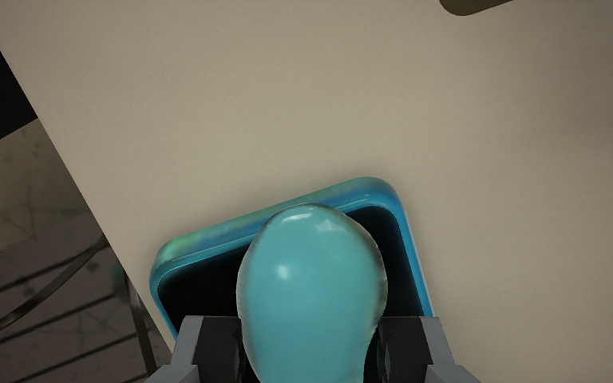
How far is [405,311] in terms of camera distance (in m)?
0.149

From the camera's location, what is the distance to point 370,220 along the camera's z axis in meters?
0.137

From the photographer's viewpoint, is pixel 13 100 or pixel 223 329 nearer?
pixel 223 329

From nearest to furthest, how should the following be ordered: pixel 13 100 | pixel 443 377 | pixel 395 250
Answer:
1. pixel 443 377
2. pixel 395 250
3. pixel 13 100

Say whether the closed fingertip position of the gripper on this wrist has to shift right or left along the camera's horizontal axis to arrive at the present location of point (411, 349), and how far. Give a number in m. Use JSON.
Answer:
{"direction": "right", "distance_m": 0.023}

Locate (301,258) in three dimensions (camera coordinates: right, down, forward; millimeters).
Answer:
(-1, 15, 113)

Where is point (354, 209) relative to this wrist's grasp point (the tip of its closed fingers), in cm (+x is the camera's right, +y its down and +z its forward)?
(1.2, -3.2, 0.4)

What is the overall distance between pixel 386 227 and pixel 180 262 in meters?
0.059

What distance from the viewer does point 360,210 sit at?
135 mm

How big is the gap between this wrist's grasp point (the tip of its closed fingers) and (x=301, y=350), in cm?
0.9

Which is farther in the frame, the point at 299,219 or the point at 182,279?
the point at 182,279

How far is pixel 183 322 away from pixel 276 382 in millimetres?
29

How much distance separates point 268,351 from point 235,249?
0.098ft

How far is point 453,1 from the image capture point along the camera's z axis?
128mm

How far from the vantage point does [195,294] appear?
0.143 metres

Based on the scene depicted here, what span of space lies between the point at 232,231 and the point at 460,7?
0.281 feet

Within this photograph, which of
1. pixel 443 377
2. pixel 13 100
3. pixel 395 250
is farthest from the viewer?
pixel 13 100

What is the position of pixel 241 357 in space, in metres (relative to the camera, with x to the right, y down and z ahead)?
(-0.017, 0.042, 0.125)

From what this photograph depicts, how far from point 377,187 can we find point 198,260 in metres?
0.054

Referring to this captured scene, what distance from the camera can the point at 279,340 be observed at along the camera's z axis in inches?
4.79

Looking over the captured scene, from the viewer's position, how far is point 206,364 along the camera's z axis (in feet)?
0.363

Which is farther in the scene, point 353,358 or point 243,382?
point 243,382

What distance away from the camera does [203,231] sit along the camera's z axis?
0.476ft

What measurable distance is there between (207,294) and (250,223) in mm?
25

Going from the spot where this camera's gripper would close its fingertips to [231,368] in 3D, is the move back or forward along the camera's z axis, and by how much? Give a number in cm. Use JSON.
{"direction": "back", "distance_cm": 2.0}

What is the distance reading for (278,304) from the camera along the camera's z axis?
117 millimetres

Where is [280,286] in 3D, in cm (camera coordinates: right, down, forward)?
(-0.6, 2.2, 11.6)
